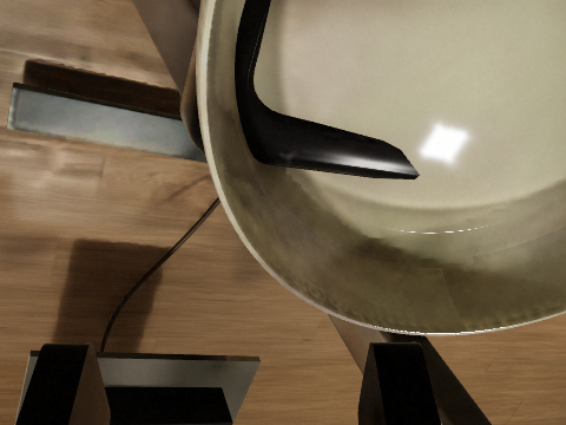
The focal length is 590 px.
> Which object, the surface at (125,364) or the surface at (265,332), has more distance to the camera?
the surface at (265,332)
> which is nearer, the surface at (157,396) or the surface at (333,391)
the surface at (157,396)
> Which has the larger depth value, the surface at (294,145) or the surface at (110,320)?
the surface at (110,320)
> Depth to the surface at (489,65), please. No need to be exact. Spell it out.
twenty-seven centimetres
